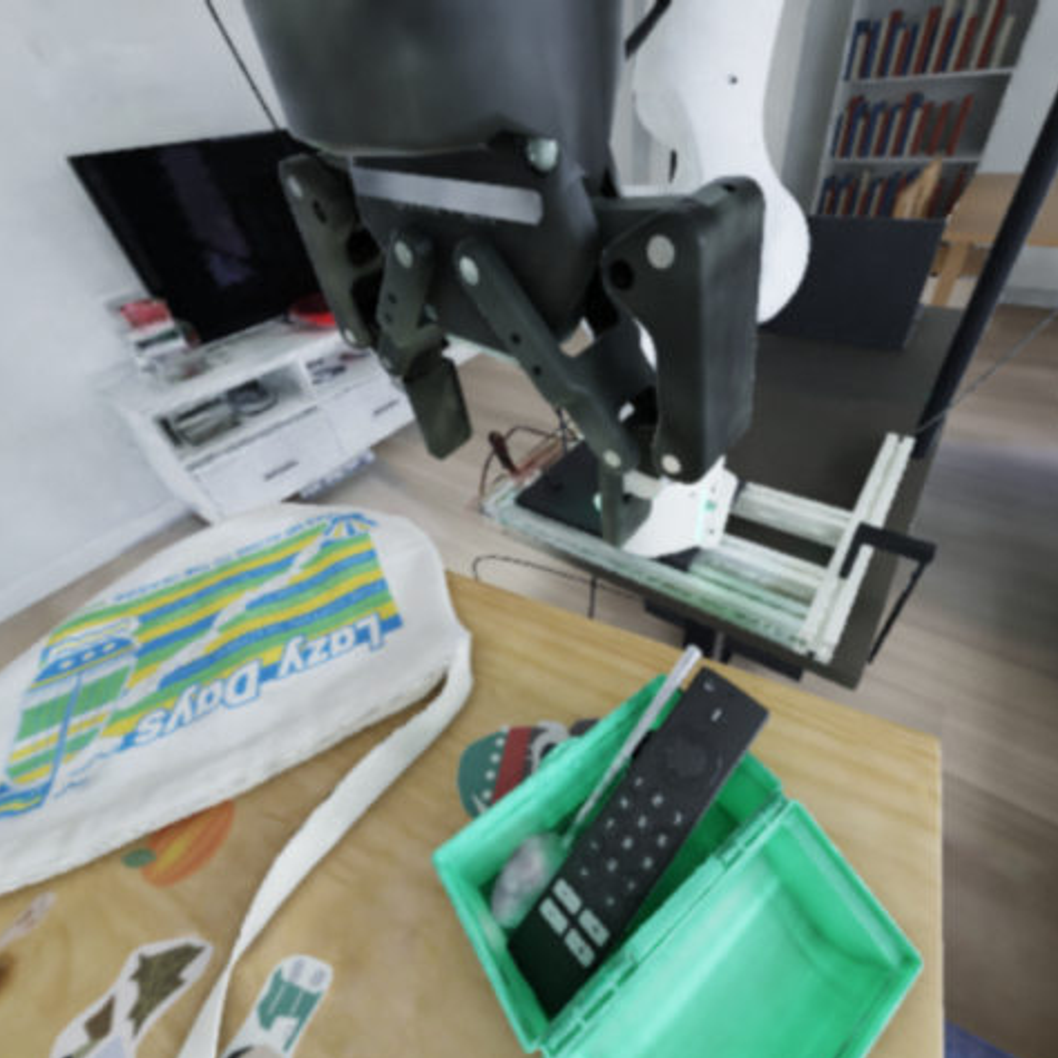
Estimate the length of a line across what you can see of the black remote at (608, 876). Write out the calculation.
Physical span ≈ 15.6 cm
Edges: (531, 986), (741, 689)
Span in the image = √((741 - 531)² + (986 - 689)²) = 364 px
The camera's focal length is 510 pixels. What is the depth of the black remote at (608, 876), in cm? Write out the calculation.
Depth = focal length · physical span / span in the image = 510 · 15.6 / 364 = 21.9 cm
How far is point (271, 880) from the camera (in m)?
0.251
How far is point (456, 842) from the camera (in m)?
0.222
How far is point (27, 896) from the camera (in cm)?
27.4
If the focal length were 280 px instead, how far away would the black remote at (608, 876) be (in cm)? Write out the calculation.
Depth = focal length · physical span / span in the image = 280 · 15.6 / 364 = 12.0 cm
